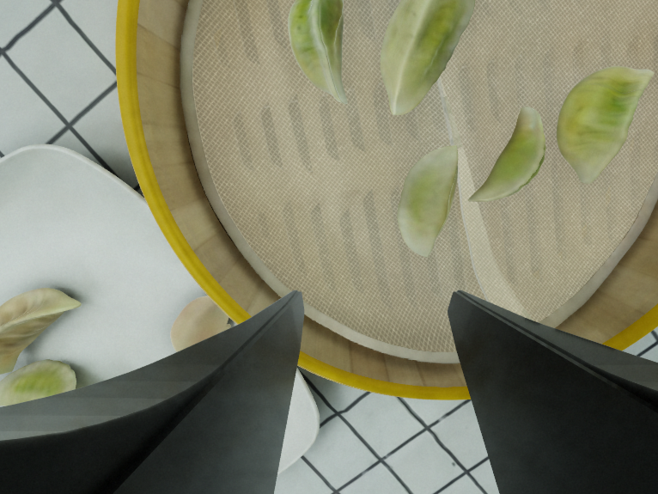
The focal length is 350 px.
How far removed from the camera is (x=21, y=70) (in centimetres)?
19.1

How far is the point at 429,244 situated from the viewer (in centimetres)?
16.0

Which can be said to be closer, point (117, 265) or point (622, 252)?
point (622, 252)

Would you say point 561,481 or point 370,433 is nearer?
point 561,481

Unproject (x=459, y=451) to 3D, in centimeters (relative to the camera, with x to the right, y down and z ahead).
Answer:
(9.1, 13.9, 25.3)

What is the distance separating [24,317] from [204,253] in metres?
0.11

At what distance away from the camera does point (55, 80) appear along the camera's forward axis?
19.2cm

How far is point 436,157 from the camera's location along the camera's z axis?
0.513ft

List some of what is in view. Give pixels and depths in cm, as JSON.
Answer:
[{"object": "green dumpling", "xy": [420, 203], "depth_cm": 16.3}]

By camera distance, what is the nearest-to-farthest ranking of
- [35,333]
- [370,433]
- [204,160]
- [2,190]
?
1. [204,160]
2. [2,190]
3. [35,333]
4. [370,433]

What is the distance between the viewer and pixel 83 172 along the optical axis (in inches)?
7.31

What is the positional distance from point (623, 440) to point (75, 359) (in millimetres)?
266

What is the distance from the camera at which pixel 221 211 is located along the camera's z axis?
0.18 meters

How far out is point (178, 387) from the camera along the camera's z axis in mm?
46

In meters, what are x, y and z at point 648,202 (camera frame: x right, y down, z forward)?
(0.165, -0.024, 0.169)

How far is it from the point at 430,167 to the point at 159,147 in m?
0.12

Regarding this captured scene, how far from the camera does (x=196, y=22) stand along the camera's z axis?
15.1cm

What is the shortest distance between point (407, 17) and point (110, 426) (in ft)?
0.52
